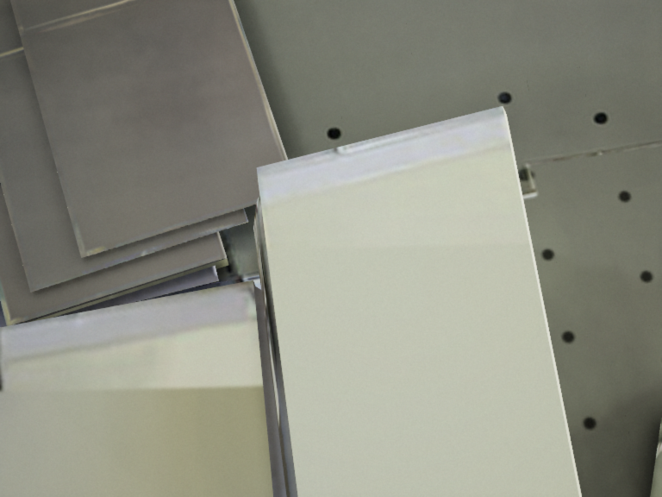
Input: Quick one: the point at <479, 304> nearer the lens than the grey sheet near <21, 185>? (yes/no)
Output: Yes
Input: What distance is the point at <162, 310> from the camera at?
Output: 53.8 cm
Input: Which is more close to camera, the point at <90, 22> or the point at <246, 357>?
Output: The point at <246, 357>
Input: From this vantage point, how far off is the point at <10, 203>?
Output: 61.8 cm
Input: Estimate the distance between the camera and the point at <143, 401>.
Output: 52.5 cm
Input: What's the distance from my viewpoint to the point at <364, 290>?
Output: 49.9 cm
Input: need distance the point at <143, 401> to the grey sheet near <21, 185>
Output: 14.3 cm
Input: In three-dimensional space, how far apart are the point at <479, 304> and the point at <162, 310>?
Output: 12.3 cm
